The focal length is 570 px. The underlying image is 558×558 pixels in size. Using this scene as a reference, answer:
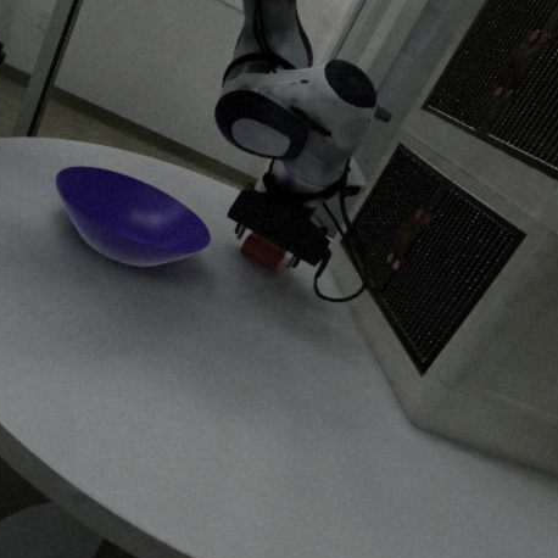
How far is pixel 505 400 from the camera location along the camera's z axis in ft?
2.23

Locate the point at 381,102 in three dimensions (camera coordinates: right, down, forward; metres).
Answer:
(0.344, -0.591, 1.922)

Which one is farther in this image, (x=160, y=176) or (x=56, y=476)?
(x=160, y=176)

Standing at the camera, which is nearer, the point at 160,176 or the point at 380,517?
the point at 380,517

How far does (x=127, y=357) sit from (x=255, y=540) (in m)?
0.20

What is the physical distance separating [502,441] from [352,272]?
1.149ft

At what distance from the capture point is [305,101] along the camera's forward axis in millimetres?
626

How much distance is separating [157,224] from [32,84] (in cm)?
158.1

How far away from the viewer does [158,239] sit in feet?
2.50

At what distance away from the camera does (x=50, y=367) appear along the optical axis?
46.3 cm

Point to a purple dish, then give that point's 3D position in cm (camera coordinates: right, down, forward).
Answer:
(132,204), at (-20.2, -10.3, 77.6)

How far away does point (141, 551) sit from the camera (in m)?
0.38

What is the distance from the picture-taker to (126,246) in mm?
627

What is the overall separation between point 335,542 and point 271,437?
10.8 cm

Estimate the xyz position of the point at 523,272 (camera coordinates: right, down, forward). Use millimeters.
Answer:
(256, -7, 612)

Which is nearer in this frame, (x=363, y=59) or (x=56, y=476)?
(x=56, y=476)

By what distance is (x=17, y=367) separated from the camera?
444 mm

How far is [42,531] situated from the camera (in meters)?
1.15
